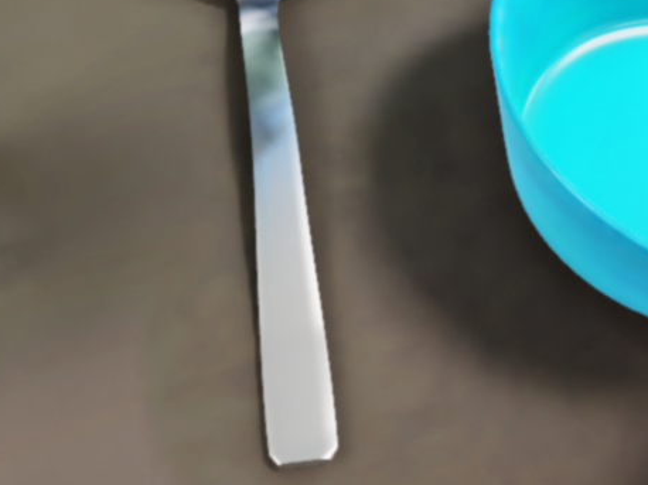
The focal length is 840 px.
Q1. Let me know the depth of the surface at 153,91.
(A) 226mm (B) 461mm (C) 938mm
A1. (A) 226mm

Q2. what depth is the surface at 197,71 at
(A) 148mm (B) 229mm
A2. (B) 229mm

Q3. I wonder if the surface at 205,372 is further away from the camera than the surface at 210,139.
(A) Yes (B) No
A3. (B) No

